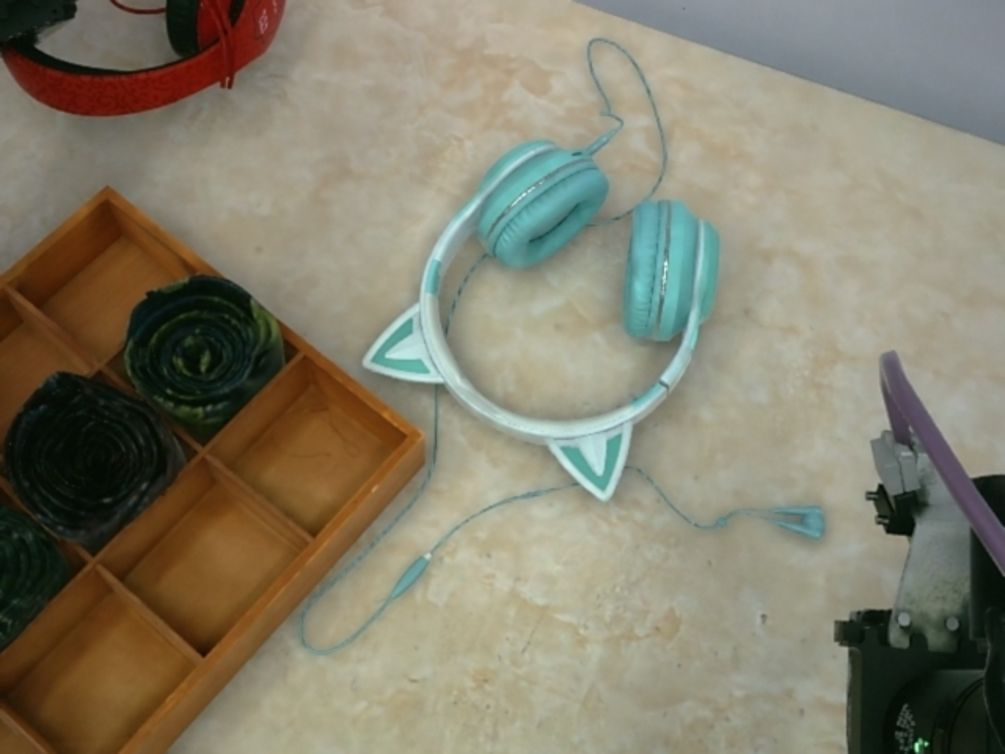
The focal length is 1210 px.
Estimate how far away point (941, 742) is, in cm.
42.8
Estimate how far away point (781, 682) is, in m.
0.701
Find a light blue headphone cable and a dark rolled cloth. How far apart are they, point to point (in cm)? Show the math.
Light blue headphone cable: pixel (424, 560), depth ≈ 71.6 cm
Dark rolled cloth: pixel (101, 451), depth ≈ 67.5 cm
Offset across the image ≈ 19.0 cm
Depth offset = 71.6 - 67.5 = 4.1 cm
Total distance = sqrt(offset across the image^2 + depth offset^2) = sqrt(19.0^2 + 4.1^2) = 19.4 cm
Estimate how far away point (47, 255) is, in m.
0.743
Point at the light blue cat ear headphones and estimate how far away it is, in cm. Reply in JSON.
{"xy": [561, 198], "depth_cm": 74.3}
